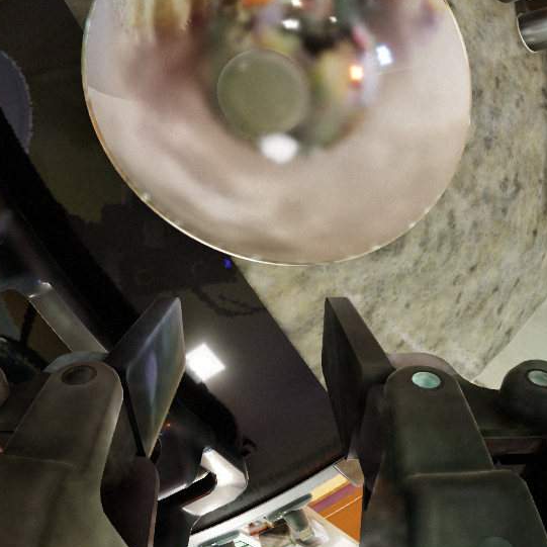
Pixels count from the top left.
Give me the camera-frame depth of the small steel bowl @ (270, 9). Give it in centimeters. 10.7 cm
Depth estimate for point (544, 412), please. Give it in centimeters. 3.1 cm
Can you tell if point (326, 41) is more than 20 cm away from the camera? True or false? false
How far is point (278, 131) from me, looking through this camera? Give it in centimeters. 13.3 cm
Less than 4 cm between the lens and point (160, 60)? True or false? false
